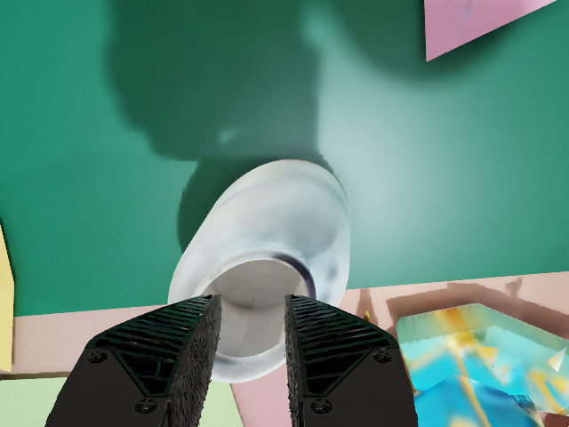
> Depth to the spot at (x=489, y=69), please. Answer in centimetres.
27.3cm.
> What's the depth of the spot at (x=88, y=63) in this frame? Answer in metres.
0.274m, roughly.
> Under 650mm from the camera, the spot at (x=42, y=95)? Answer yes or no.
yes
